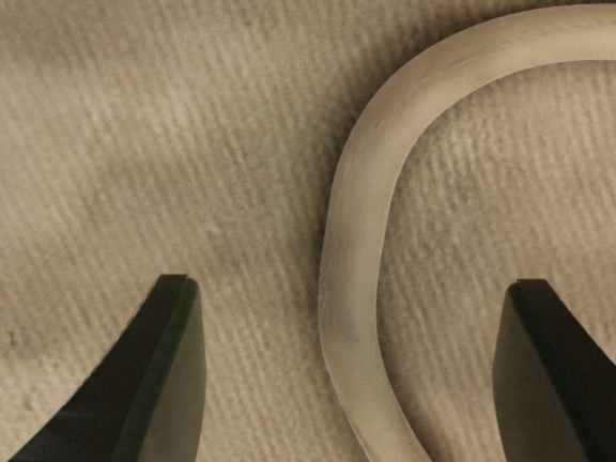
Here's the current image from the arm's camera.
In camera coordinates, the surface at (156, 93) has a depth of 191 millimeters.
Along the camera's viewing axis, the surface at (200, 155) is 197 millimeters out.
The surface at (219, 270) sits 205 millimeters from the camera.
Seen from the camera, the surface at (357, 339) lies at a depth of 190 millimeters.
